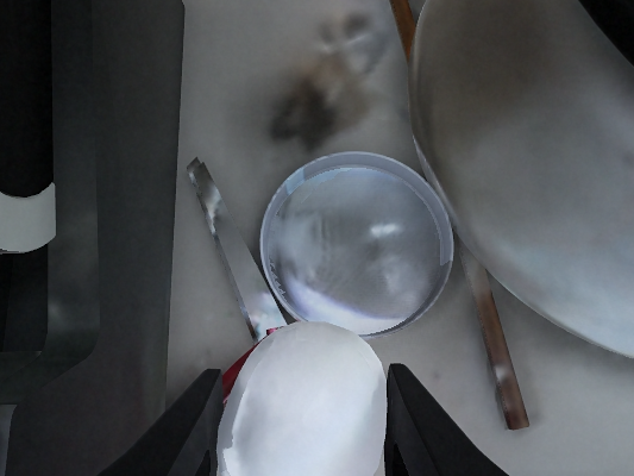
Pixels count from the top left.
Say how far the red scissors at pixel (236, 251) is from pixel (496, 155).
3.8 in
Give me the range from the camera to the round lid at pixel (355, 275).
8.3 in
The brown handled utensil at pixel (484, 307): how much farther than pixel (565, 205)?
2.2 in
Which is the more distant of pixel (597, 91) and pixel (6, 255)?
pixel (6, 255)
